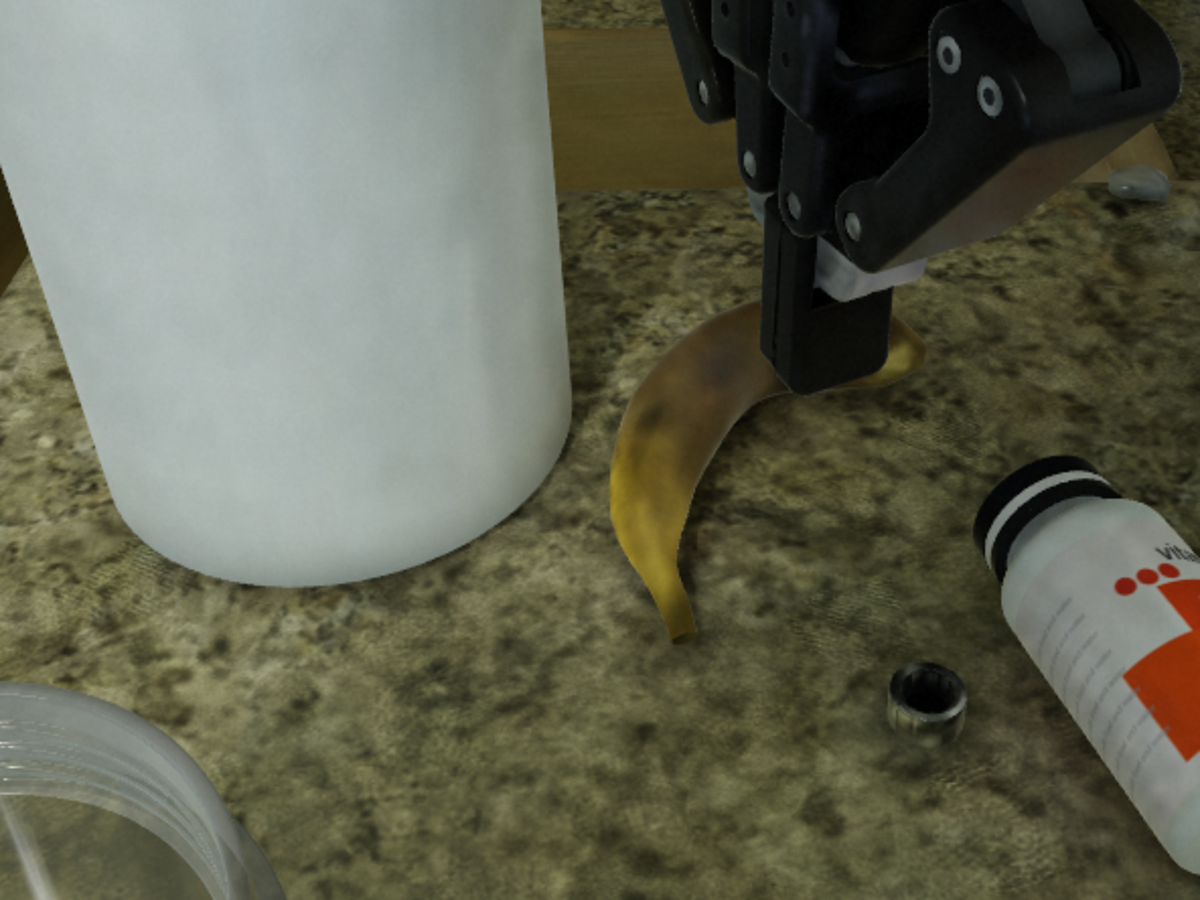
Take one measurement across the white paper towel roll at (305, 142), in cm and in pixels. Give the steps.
Actual span ~ 14.2 cm
Opposite edges: (2, 166), (549, 123)
Span in the image = sqrt((549 - 2)**2 + (166 - 123)**2) = 549 px
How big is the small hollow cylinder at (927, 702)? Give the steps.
Actual span ~ 2.2 cm
Opposite edges: (927, 660), (927, 747)
Span in the image = 747 - 660 = 87 px
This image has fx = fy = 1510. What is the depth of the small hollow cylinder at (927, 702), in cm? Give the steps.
Distance = focal length * actual span / span in the image = 1510 * 2.2 / 87 = 38.2 cm
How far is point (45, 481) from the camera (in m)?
0.494
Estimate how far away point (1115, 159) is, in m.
0.809
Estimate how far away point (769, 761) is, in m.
0.393
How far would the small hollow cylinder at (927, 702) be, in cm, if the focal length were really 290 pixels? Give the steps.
Distance = focal length * actual span / span in the image = 290 * 2.2 / 87 = 7.3 cm
